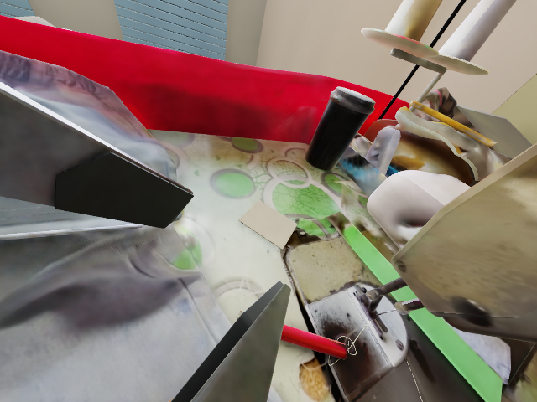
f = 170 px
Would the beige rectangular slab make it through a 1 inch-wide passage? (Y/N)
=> N
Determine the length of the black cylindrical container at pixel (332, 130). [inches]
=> 4.5
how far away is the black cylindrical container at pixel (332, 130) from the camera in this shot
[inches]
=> 11.6
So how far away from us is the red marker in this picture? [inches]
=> 5.1
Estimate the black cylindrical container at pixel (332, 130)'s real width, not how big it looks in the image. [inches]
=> 2.7
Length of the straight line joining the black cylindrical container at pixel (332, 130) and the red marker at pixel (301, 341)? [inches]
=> 11.8
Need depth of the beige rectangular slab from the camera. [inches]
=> 8.7
